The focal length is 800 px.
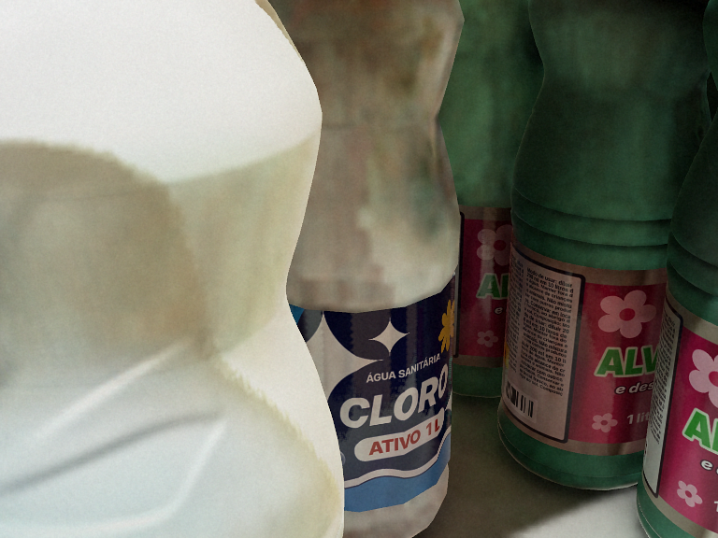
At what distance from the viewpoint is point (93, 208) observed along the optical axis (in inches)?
3.80

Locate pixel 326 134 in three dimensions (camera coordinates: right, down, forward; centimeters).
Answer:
(-1.0, -4.2, 24.9)

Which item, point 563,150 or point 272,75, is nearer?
point 272,75

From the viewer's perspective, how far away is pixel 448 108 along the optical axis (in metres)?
0.36

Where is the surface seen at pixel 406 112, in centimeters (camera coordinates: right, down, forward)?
(1.5, -4.9, 25.0)

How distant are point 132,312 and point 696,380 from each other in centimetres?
21.9

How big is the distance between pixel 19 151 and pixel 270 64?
3.6 cm

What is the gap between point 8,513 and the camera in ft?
0.38

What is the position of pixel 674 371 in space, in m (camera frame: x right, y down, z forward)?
(0.110, 0.036, 0.279)

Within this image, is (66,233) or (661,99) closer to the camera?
(66,233)

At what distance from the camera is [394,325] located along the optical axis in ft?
0.88

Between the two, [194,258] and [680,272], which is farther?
[680,272]

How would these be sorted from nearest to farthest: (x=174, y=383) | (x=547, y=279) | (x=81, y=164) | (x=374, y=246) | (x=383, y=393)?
1. (x=81, y=164)
2. (x=174, y=383)
3. (x=374, y=246)
4. (x=383, y=393)
5. (x=547, y=279)

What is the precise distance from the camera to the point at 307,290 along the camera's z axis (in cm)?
26.3

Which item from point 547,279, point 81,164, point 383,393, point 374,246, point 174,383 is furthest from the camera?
point 547,279

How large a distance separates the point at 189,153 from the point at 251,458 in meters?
0.05

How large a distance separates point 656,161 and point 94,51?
9.15 inches

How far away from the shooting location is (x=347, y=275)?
25.8 cm

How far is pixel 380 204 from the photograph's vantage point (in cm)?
25.3

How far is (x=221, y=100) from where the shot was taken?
0.10 meters

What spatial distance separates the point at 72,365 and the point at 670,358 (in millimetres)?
227

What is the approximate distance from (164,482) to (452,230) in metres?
0.17

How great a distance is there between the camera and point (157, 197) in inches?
3.91
